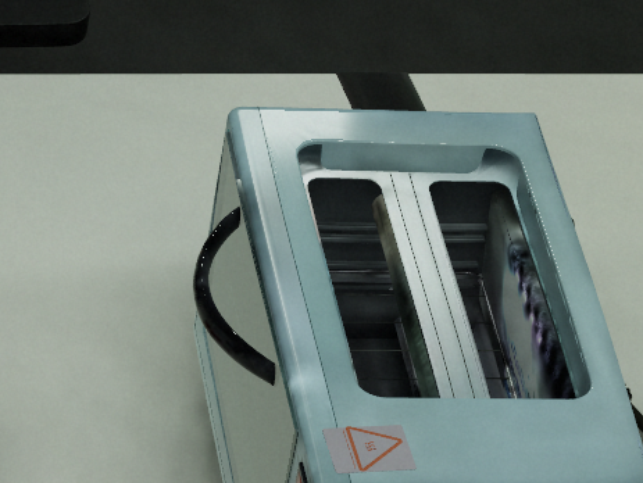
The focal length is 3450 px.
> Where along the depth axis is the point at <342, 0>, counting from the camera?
roughly 3.72 m
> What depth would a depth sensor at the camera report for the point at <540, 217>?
roughly 1.91 m
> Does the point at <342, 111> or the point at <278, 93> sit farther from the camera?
the point at <278, 93>
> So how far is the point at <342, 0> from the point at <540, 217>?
roughly 1.83 m
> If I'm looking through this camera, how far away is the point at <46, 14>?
roughly 2.31 m
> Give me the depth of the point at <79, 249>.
roughly 2.14 m
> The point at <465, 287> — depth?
roughly 2.04 m
